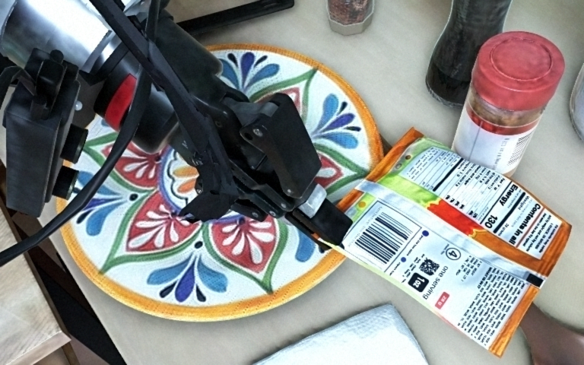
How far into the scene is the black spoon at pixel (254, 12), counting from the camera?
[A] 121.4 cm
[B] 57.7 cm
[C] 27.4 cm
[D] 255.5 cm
B
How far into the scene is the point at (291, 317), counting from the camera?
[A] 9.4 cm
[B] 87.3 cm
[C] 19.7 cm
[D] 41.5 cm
D
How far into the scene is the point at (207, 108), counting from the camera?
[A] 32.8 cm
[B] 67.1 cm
A
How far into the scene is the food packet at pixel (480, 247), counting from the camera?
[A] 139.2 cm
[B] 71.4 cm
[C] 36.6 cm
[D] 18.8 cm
C
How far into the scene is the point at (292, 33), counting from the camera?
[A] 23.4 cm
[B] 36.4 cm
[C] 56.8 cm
C
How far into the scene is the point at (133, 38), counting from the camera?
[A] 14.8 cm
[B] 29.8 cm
A
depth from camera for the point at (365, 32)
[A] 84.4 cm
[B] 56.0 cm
B
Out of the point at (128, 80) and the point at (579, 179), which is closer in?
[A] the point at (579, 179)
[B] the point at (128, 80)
B
